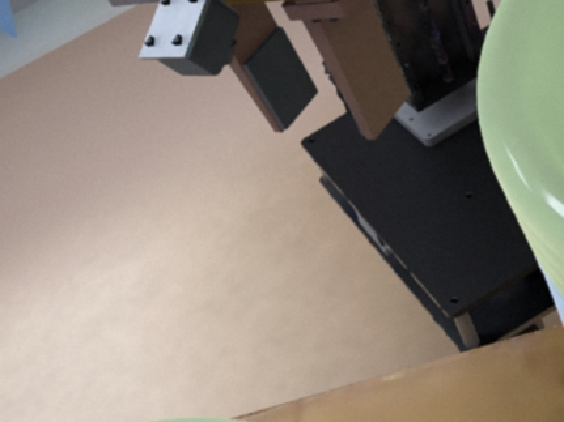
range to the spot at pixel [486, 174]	4 ft
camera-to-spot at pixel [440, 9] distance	4 ft
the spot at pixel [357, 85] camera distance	1 ft
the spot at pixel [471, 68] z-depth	5 ft
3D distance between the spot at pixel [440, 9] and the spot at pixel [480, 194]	1 ft
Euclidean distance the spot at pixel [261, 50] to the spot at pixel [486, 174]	3 ft
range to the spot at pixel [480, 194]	4 ft
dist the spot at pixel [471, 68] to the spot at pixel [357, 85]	4 ft
